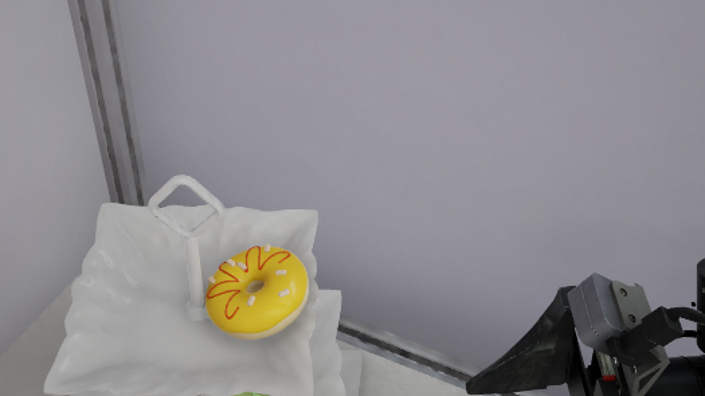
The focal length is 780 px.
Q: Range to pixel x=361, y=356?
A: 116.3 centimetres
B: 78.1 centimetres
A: B: 78.1 centimetres
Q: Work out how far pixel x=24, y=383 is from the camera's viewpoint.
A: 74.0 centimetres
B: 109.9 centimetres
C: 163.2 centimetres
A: A: 74.0 centimetres
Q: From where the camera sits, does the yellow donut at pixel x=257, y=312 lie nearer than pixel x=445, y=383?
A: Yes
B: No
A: A: Yes
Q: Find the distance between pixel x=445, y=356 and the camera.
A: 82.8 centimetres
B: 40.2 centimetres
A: A: 82.8 centimetres
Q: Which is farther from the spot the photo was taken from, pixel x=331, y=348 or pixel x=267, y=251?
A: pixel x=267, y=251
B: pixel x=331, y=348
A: B: pixel x=331, y=348
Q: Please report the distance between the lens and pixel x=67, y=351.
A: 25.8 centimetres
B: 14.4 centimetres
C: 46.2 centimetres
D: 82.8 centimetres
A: C: 46.2 centimetres
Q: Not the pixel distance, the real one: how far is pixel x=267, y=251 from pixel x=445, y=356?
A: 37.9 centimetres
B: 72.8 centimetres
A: A: 37.9 centimetres
